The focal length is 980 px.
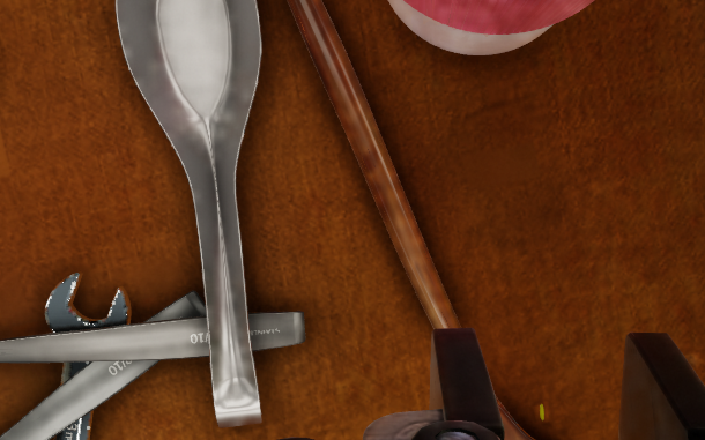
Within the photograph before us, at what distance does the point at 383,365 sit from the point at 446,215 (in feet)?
0.183

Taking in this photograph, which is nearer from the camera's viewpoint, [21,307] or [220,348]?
[220,348]

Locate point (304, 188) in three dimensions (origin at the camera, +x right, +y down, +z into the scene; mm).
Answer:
(-16, -11, 332)

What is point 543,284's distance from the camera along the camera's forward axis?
0.331 meters

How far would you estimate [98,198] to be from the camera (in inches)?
13.20

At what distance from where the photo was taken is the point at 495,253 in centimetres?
33.1

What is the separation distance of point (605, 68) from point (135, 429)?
0.201 metres

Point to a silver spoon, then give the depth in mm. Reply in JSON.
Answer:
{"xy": [200, 64], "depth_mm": 326}

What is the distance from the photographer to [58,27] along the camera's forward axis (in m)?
0.333

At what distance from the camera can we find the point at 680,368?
0.149 metres

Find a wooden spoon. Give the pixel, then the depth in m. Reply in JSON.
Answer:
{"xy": [428, 277], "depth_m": 0.321}

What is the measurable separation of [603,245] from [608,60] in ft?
0.204

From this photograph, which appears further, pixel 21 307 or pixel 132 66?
pixel 21 307

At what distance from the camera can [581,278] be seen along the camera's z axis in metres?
0.331

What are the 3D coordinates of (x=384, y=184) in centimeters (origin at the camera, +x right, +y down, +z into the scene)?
(1.0, -1.2, 32.1)

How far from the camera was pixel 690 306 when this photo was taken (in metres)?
0.331

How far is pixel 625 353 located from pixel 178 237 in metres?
0.201

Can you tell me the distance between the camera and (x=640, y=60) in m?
0.326

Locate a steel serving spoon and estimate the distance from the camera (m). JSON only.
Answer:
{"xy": [128, 337], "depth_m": 0.322}
